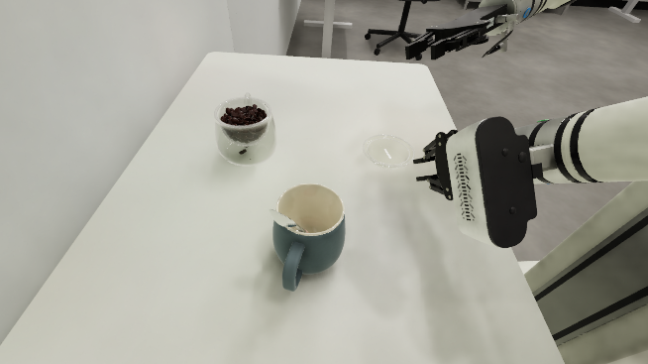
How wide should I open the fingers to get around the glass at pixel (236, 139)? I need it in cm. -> The glass at pixel (236, 139) is roughly 9.9 centimeters across.
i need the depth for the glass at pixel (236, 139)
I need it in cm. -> Along the camera's viewing axis, the glass at pixel (236, 139) is 46.0 centimeters out.
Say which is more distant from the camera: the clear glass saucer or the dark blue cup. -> Of the clear glass saucer and the dark blue cup, the one with the larger depth is the clear glass saucer.
